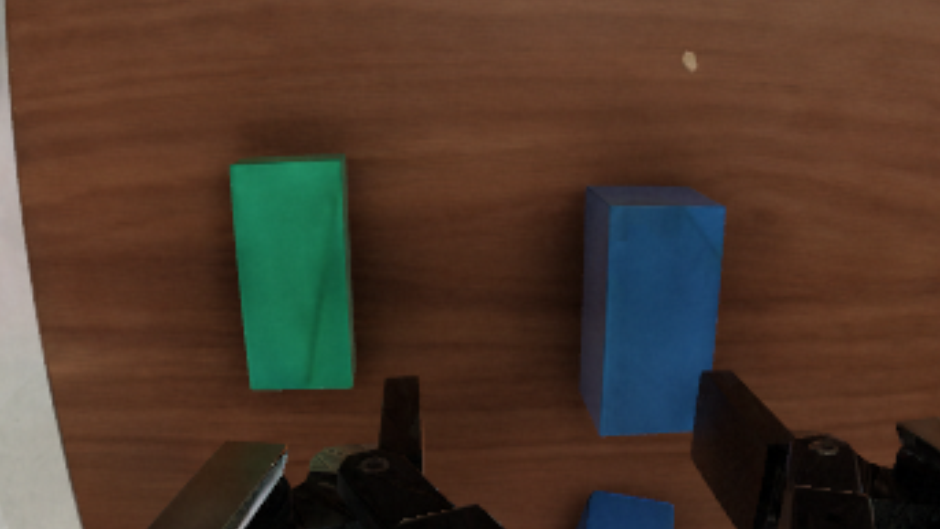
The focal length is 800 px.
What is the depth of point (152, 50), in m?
0.194
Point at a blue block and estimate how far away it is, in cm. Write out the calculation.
Pixel: (642, 269)
Opposite edges: (648, 432), (655, 186)
Size in pixels = √((655 - 648)² + (432 - 186)²) = 246 px
Real size ≈ 6.3 cm
Depth = focal length × real size / size in pixels = 800 × 6.3 / 246 = 20.5 cm
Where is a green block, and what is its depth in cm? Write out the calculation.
Pixel: (278, 324)
Opposite edges: (287, 156), (298, 388)
Size in pixels = √((298 - 287)² + (388 - 156)²) = 232 px
Real size ≈ 6.1 cm
Depth = focal length × real size / size in pixels = 800 × 6.1 / 232 = 21.0 cm
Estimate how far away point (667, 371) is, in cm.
19.6
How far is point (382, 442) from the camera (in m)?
0.133
